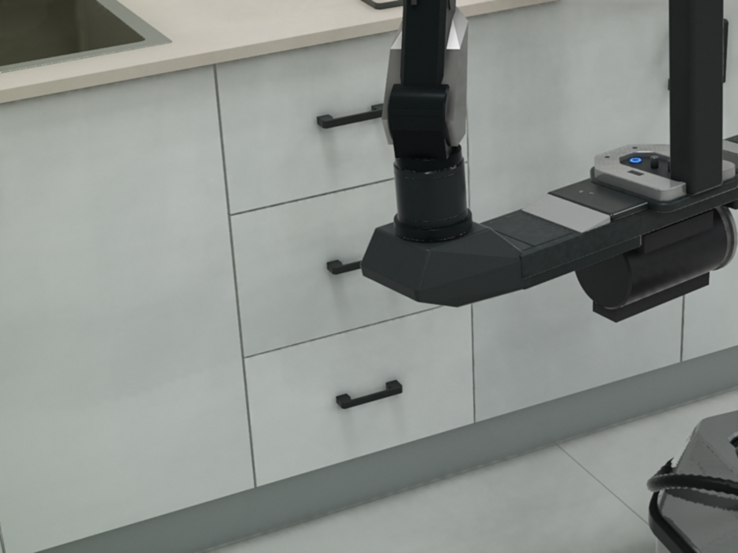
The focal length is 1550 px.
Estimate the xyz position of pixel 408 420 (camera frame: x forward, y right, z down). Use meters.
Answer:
(2.405, 0.061, 0.224)

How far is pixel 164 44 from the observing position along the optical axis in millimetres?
2052

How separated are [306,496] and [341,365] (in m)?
0.250

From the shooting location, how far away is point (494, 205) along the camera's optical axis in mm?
2323

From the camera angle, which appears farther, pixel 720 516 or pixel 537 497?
pixel 537 497

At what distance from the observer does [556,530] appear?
2379 mm

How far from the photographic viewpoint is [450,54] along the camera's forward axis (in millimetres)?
1692

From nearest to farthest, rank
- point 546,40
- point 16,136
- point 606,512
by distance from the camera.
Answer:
point 16,136, point 546,40, point 606,512

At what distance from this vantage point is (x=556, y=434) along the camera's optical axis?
2.606m

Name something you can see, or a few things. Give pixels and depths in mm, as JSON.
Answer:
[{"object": "drawer", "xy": [347, 418], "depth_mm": 2353}]

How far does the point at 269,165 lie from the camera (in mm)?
2133

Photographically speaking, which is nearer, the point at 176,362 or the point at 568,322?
the point at 176,362

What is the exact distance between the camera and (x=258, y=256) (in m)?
2.180

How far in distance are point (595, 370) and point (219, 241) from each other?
2.386ft

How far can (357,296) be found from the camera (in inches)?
89.67

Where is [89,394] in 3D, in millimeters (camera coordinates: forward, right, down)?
(2146, -389, 165)

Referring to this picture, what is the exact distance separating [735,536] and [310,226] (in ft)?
2.360

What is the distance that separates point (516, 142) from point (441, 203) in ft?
1.996
